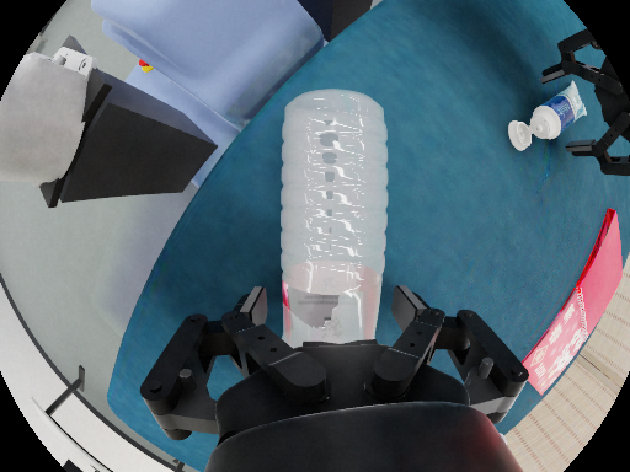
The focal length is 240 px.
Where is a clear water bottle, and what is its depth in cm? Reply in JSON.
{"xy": [321, 262], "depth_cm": 11.6}
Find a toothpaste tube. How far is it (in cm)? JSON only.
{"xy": [551, 123], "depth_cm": 12.1}
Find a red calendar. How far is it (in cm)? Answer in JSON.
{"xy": [566, 325], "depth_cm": 19.5}
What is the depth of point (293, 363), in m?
0.07
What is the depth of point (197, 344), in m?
0.08
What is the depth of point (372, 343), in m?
0.09
